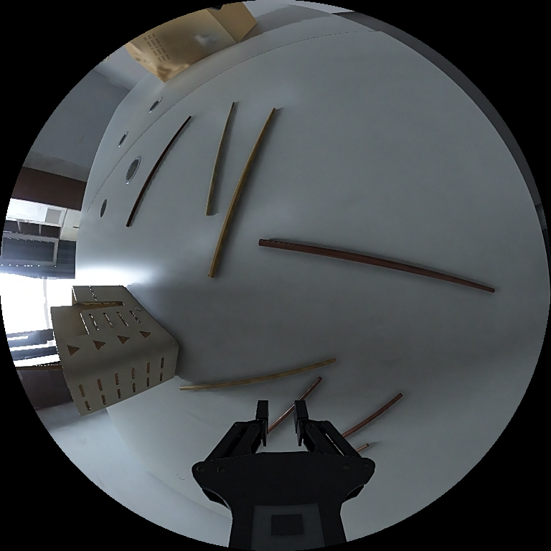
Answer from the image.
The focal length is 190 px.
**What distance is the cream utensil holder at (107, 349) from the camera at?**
It's roughly 13.9 cm from the lens.

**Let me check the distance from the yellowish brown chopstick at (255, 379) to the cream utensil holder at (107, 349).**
They're about 16.9 cm apart.

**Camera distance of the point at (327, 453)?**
That's 6.7 cm.

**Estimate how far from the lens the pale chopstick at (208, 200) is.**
Maybe 20.8 cm.

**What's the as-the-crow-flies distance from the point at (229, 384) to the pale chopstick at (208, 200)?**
That's roughly 22.1 cm.

